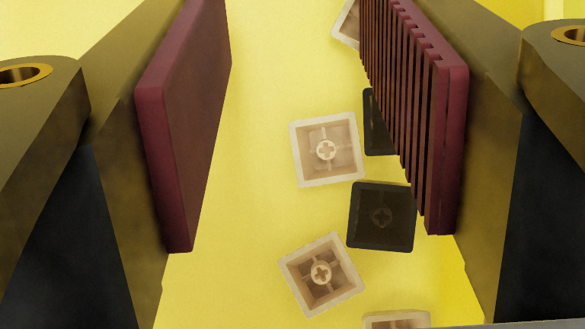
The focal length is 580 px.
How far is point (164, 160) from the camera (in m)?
0.063
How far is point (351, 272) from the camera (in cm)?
15.4
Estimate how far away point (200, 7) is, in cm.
8.9
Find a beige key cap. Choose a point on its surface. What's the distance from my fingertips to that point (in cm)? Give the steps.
Where the fingertips would meet: at (292, 14), depth ≈ 12.3 cm
Beige key cap: at (319, 164), depth ≈ 15.9 cm
Ahead = object depth - fingertip depth = 15.9 - 12.3 = 3.6 cm
Right of the fingertips ≈ 0.7 cm
Down from the fingertips ≈ 3.2 cm
Straight-line distance = √(ahead² + right² + down²) = √(3.6² + 0.7² + 3.2²) = 4.9 cm
